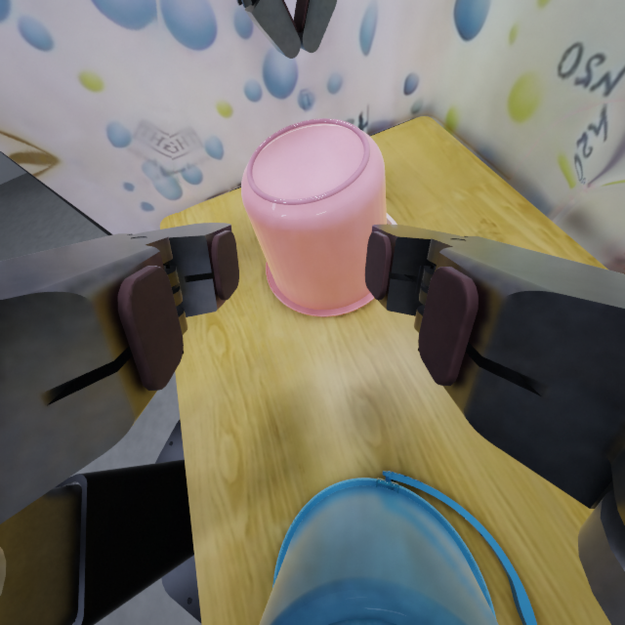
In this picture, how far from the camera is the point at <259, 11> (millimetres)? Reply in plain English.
From the viewpoint of this photo, the point at <259, 11> is 247 mm away.
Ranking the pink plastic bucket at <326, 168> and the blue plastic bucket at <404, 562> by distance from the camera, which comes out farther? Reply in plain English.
Of the two, the pink plastic bucket at <326, 168> and the blue plastic bucket at <404, 562>, the farther is the pink plastic bucket.
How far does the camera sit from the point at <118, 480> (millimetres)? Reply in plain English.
The point at <118, 480> sits 335 mm from the camera.
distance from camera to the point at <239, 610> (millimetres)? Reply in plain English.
From the viewpoint of this photo, the point at <239, 610> is 262 mm away.
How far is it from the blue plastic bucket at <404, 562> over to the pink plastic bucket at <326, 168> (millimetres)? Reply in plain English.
The direct distance between the blue plastic bucket at <404, 562> and the pink plastic bucket at <326, 168> works out to 314 mm.
